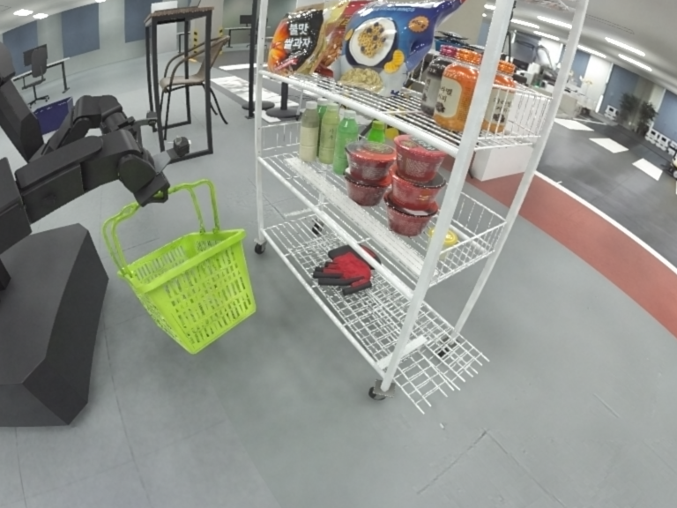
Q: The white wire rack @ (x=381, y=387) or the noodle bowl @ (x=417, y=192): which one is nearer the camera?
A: noodle bowl
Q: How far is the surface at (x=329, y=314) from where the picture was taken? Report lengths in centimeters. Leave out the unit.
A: 85.8
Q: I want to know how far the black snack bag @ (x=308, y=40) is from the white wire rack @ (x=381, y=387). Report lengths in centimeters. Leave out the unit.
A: 85.7
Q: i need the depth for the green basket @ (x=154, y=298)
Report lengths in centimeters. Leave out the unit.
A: 54.6
